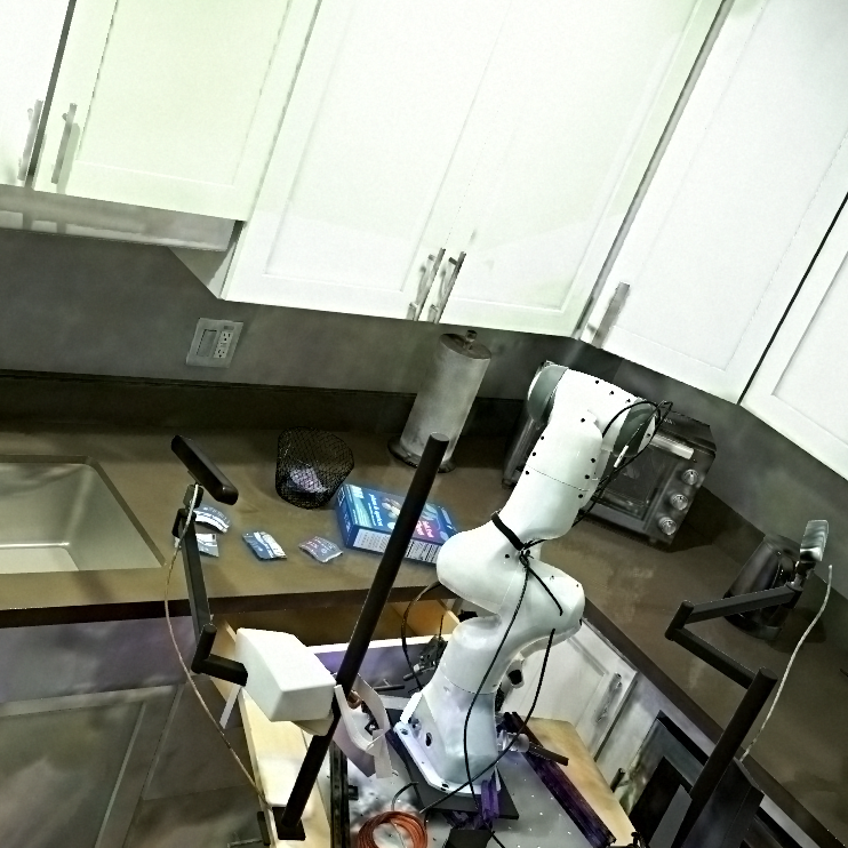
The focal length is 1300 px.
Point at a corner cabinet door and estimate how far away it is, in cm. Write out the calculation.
Position in the image: (789, 143)
Opposite edges: (676, 125), (842, 201)
Apparent span = √((842 - 676)² + (201 - 125)²) = 183 px
Real span ≈ 37.5 cm
Distance from the camera = focal length · real span / apparent span = 1300 · 37.5 / 183 = 266.4 cm
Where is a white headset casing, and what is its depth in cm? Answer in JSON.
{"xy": [266, 661], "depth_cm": 185.3}
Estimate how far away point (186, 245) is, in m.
2.311
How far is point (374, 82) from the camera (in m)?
2.298
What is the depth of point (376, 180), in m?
2.416
